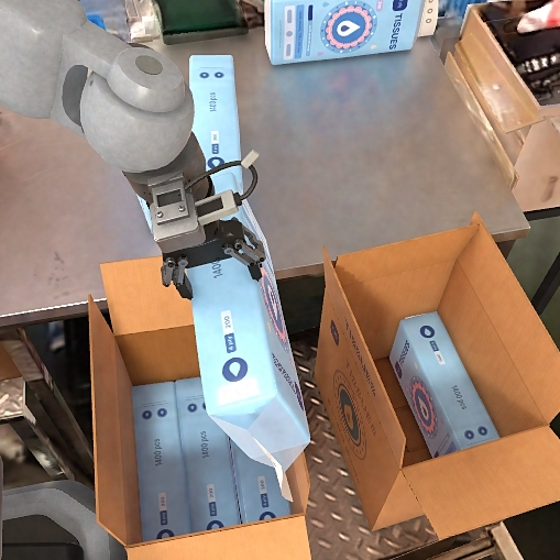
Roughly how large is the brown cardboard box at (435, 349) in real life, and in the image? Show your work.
Real span ≈ 47.0 cm
Edges: (400, 241), (493, 522)
Span in the image = √((493 - 400)² + (522 - 241)²) = 296 px
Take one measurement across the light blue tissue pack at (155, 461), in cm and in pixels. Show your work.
Real span ≈ 8.0 cm
Edges: (137, 463), (183, 459)
Span in the image = √((183 - 137)² + (463 - 459)²) = 46 px
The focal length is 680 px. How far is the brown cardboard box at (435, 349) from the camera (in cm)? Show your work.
Distance = focal length · real span / span in the image = 680 · 47.0 / 296 = 108.0 cm
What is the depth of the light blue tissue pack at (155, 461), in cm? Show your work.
Distance = focal length · real span / span in the image = 680 · 8.0 / 46 = 118.3 cm
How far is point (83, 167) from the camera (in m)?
1.364
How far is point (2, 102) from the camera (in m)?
0.585
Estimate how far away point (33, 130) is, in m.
1.414
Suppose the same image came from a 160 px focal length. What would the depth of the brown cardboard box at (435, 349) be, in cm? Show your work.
Distance = focal length · real span / span in the image = 160 · 47.0 / 296 = 25.4 cm
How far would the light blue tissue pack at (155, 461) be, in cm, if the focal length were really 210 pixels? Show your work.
Distance = focal length · real span / span in the image = 210 · 8.0 / 46 = 36.5 cm
